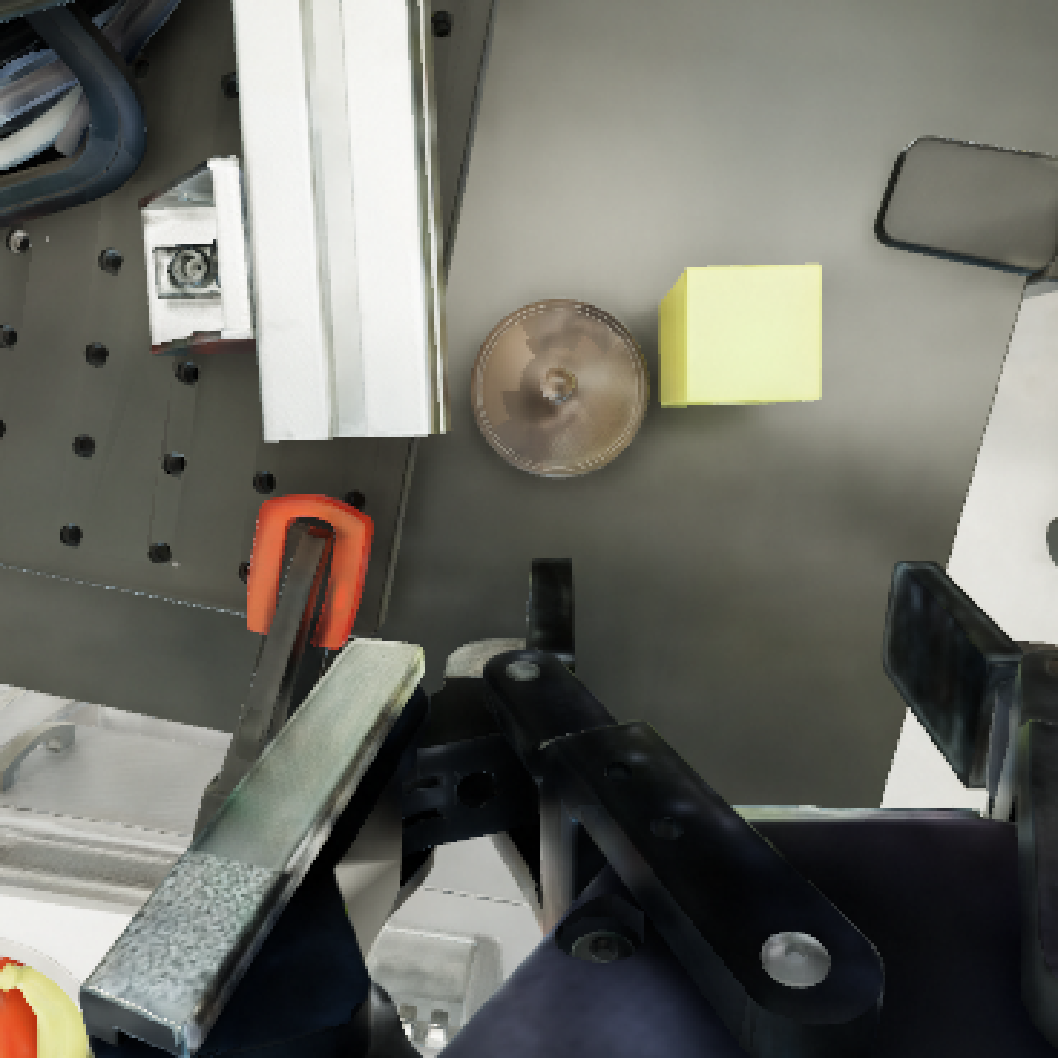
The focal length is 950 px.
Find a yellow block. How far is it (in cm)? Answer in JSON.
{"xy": [720, 355], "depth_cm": 20.8}
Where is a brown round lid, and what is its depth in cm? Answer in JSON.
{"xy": [593, 386], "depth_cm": 25.9}
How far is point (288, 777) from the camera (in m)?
0.097
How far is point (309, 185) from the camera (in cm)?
21.4
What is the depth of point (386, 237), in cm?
21.5
